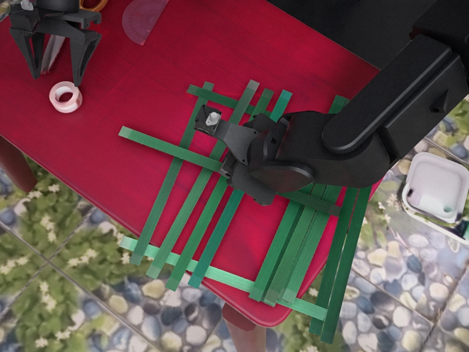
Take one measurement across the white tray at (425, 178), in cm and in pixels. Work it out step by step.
True size: about 15.0 cm
Edges: (406, 177), (466, 197)
Size in pixels = sqrt((466 - 406)^2 + (197 - 177)^2) = 63 px
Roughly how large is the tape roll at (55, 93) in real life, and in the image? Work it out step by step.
True size: about 4.8 cm
Edges: (58, 83), (72, 111)
Size in pixels = sqrt((72 - 58)^2 + (111 - 83)^2) = 31 px
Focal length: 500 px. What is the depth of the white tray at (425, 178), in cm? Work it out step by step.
Depth = focal length * true size / size in pixels = 500 * 15.0 / 63 = 119.0 cm
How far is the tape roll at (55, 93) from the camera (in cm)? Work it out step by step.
Depth = focal length * true size / size in pixels = 500 * 4.8 / 31 = 77.4 cm
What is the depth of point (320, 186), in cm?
71.7
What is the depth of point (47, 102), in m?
0.763
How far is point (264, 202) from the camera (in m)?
0.619
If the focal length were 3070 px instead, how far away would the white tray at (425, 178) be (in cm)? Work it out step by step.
Depth = focal length * true size / size in pixels = 3070 * 15.0 / 63 = 731.0 cm
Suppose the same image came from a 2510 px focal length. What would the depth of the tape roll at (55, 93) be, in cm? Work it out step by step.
Depth = focal length * true size / size in pixels = 2510 * 4.8 / 31 = 388.6 cm
